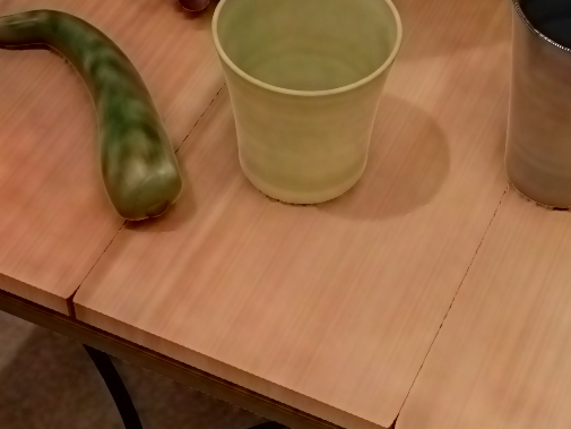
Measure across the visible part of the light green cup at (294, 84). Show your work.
True size ≈ 7.2 cm
Endpoints: (230, 99), (393, 63)
Size in pixels = √((393 - 230)² + (99 - 63)²) = 167 px
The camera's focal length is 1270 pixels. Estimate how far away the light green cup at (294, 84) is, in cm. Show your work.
Distance = focal length × true size / size in pixels = 1270 × 7.2 / 167 = 54.8 cm
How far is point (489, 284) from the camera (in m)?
0.558
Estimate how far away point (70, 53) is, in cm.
61.6
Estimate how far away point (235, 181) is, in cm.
58.8
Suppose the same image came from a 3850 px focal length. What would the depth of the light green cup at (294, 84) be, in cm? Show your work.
Distance = focal length × true size / size in pixels = 3850 × 7.2 / 167 = 166.0 cm
